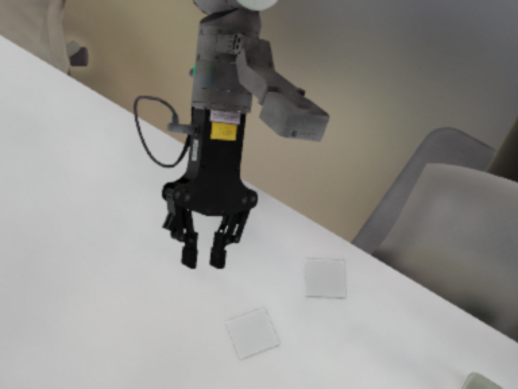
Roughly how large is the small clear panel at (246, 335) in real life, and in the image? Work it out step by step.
Real size: about 4.9 cm
Edges: (232, 341), (272, 325)
Size in pixels = sqrt((272 - 232)^2 + (341 - 325)^2) = 43 px
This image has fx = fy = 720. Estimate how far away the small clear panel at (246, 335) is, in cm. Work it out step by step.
Depth = focal length * real size / size in pixels = 720 * 4.9 / 43 = 82.0 cm
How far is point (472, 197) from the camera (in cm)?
79.1
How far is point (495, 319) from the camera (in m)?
0.886
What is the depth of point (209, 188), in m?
0.666
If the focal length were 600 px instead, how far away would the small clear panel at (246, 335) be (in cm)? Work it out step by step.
Depth = focal length * real size / size in pixels = 600 * 4.9 / 43 = 68.4 cm
